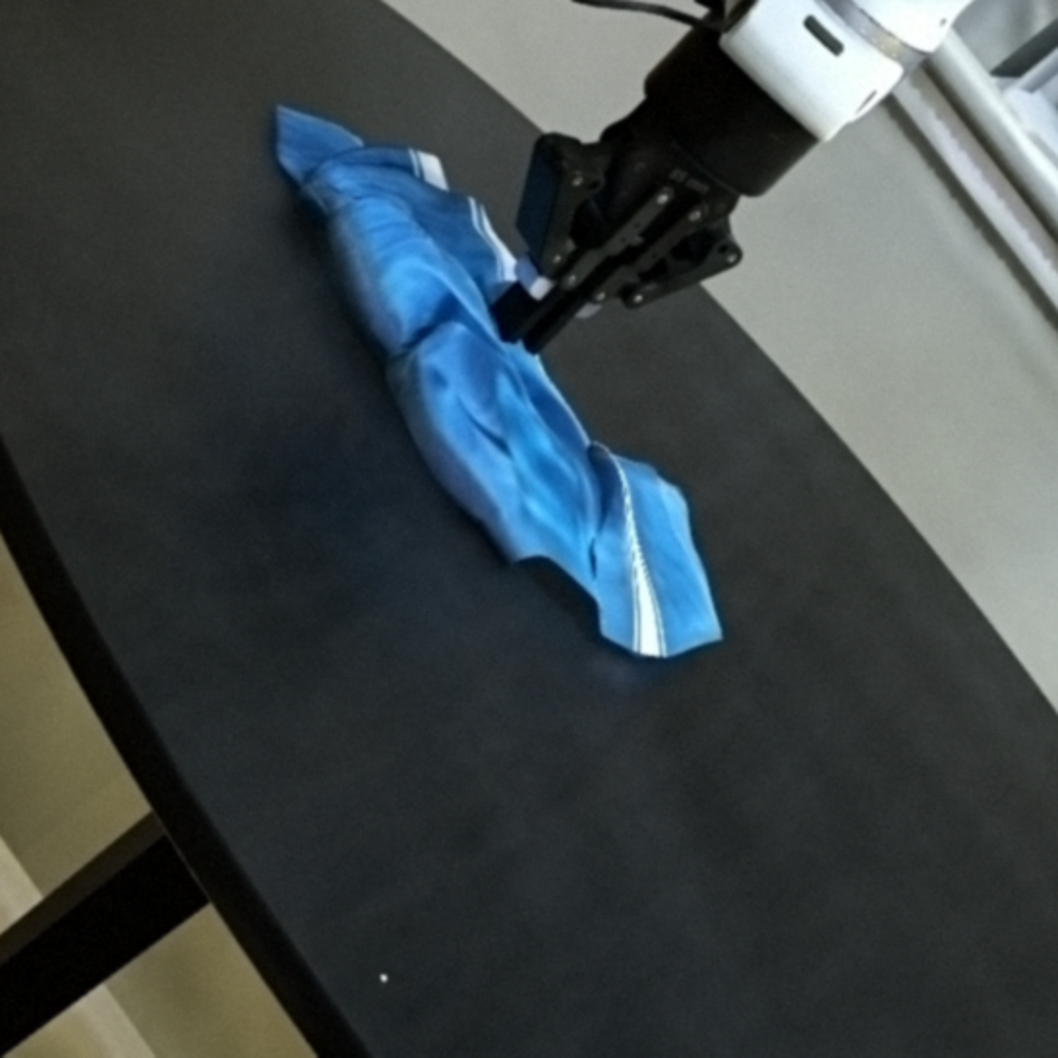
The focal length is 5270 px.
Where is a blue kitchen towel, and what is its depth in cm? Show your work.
Location: (470, 428)
Endpoints: (297, 112), (676, 653)
Size in pixels = sqrt((676 - 297)**2 + (653 - 112)**2) = 661 px
True size ~ 30.6 cm
Depth = focal length * true size / size in pixels = 5270 * 30.6 / 661 = 244.0 cm
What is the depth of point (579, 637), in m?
2.264
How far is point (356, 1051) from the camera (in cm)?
180.4
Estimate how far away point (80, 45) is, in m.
2.241
